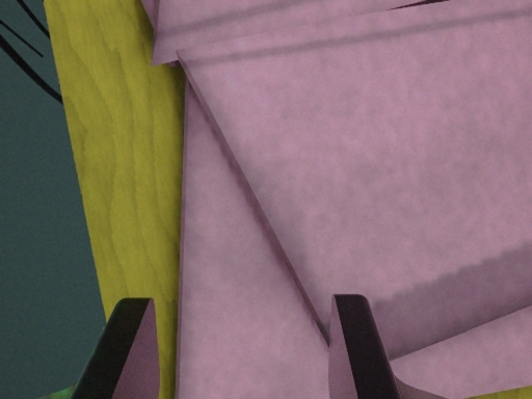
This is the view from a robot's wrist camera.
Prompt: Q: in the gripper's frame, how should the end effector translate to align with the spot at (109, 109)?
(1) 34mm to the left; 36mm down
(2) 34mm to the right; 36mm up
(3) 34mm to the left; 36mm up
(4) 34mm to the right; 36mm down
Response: 3

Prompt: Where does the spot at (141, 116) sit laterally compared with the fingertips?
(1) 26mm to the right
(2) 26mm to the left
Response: 2

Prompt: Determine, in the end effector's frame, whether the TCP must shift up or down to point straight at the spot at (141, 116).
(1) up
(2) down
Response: 1

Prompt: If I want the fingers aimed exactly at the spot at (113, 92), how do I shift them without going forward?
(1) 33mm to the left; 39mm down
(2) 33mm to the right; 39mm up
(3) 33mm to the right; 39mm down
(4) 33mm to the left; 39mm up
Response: 4

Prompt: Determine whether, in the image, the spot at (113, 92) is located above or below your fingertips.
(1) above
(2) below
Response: 1

